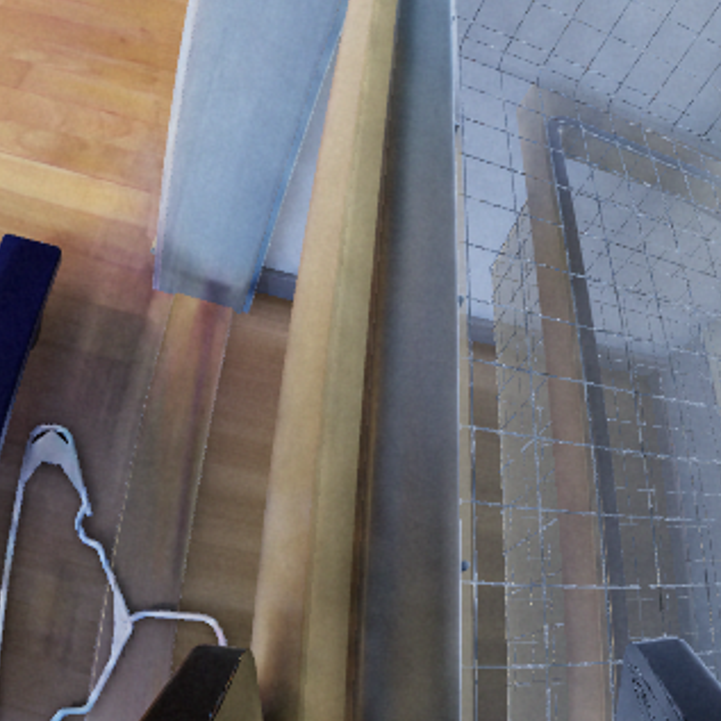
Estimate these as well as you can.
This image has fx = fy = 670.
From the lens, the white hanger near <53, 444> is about 70.3 centimeters away.
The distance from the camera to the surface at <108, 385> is 76.4 centimeters.
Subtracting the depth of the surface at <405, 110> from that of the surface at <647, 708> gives -3.9 centimeters.
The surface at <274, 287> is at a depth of 87.6 centimeters.
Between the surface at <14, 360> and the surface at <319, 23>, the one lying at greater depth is the surface at <14, 360>.
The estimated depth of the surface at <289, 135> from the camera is 59.4 centimeters.
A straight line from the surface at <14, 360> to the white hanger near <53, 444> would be 10.6 centimeters long.
